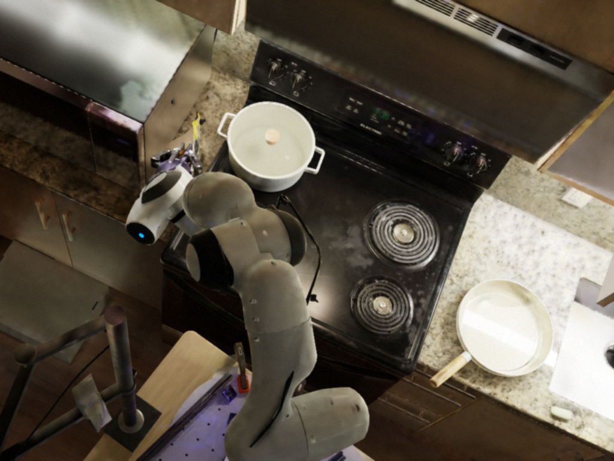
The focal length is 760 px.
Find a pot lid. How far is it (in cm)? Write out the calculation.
Location: (252, 137)
Endpoints: (231, 120), (310, 160)
Span in the image = √((310 − 231)² + (160 − 120)²) = 89 px
Physical span ≈ 24.7 cm
Distance = focal length × physical span ÷ span in the image = 760 × 24.7 ÷ 89 = 210.9 cm
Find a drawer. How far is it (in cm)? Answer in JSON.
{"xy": [395, 403], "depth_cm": 263.2}
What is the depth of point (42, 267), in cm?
277.8
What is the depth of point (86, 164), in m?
2.155
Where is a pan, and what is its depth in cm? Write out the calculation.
Location: (488, 324)
Endpoints: (481, 282), (494, 373)
Span in the image = √((494 − 481)² + (373 − 282)²) = 92 px
Physical span ≈ 27.5 cm
Distance = focal length × physical span ÷ span in the image = 760 × 27.5 ÷ 92 = 227.2 cm
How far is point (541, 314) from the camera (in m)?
2.239
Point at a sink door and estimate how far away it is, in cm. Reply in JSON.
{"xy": [499, 440], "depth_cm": 251.7}
